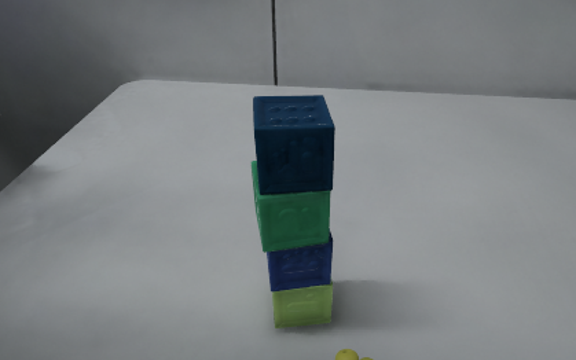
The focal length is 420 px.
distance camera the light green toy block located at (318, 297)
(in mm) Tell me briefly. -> Roughly 381 millimetres.
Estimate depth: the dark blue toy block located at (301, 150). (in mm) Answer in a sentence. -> It's 288 millimetres away.
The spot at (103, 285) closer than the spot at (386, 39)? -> yes
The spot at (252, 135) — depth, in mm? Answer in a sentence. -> The spot at (252, 135) sits about 728 millimetres away.
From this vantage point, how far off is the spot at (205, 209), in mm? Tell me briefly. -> Maybe 557 millimetres.
